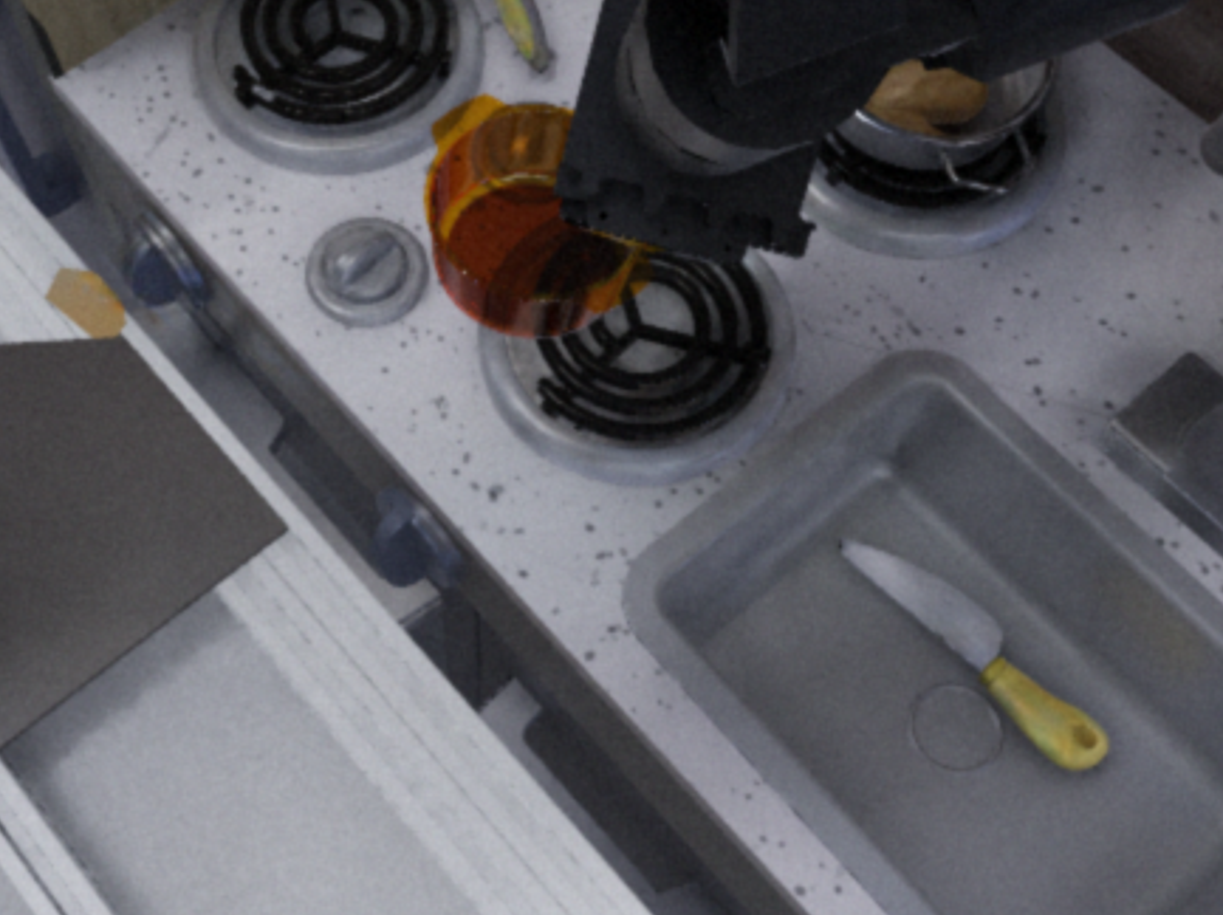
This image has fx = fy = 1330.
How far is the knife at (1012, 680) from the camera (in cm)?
54.6
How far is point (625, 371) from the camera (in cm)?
54.0
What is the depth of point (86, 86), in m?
0.62
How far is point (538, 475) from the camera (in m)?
0.55
